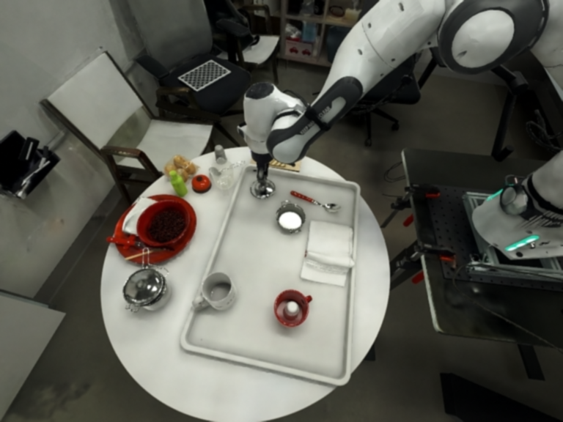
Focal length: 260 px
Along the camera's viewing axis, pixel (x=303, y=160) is 106.1 cm out.
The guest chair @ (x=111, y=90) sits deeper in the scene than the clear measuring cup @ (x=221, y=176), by 41.4 cm.
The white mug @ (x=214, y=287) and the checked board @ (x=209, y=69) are 152.5 cm apart.
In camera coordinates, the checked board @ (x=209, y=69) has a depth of 171.9 cm.
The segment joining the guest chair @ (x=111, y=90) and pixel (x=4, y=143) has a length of 55.6 cm.
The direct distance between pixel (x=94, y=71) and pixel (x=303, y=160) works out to 118.6 cm.
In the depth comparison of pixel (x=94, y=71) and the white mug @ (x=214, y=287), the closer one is the white mug @ (x=214, y=287).
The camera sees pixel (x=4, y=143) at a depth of 105.4 cm.
